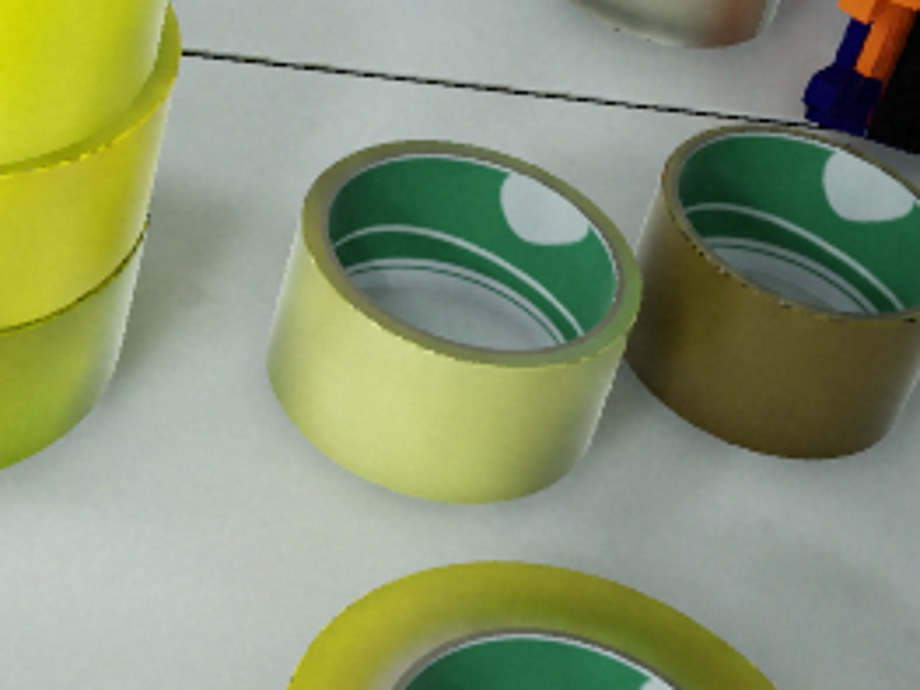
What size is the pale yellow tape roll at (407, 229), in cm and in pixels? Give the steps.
Actual size ≈ 8.7 cm
Edge pixels: (287, 268), (615, 377)
Apparent size = √((615 - 287)² + (377 - 268)²) = 346 px
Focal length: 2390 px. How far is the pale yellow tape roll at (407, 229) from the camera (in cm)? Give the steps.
Depth = focal length × actual size / apparent size = 2390 × 8.7 / 346 = 60.1 cm
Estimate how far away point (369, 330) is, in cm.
58.4
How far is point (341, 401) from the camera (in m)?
0.60
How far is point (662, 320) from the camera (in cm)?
64.7
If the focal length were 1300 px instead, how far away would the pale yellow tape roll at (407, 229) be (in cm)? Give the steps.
Depth = focal length × actual size / apparent size = 1300 × 8.7 / 346 = 32.7 cm
